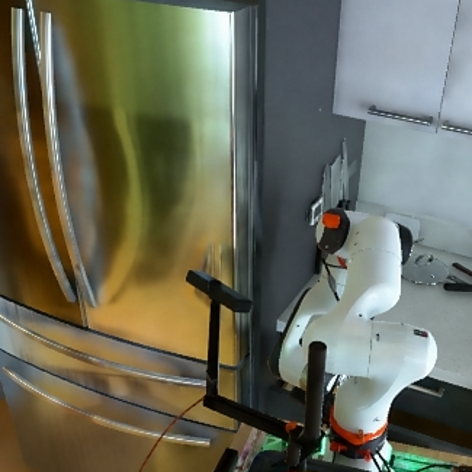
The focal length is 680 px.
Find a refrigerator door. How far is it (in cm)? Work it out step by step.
Position in the image: (122, 154)
Edge pixels: (51, 167), (251, 167)
Size in the image = 251 − 51 = 200 px
True size ≈ 46.5 cm
Depth = focal length × true size / size in the image = 680 × 46.5 / 200 = 158.1 cm
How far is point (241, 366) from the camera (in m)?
1.877
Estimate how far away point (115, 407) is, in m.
2.096
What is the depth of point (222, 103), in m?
1.416
